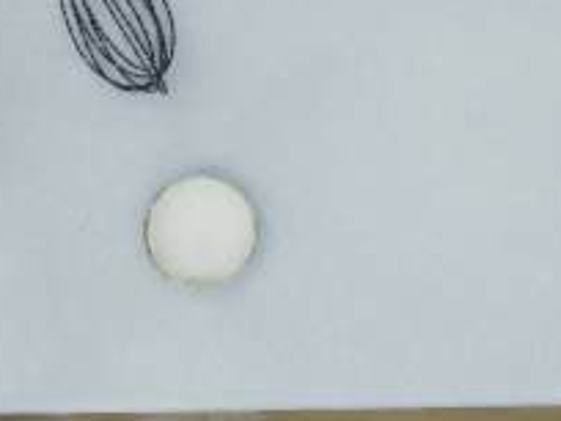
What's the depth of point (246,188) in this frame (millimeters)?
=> 949 mm
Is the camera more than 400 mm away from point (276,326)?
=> yes
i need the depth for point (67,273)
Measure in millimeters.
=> 949 mm
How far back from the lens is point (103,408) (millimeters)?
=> 942 mm
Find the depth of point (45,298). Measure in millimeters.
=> 949 mm
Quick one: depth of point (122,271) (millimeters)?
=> 948 mm
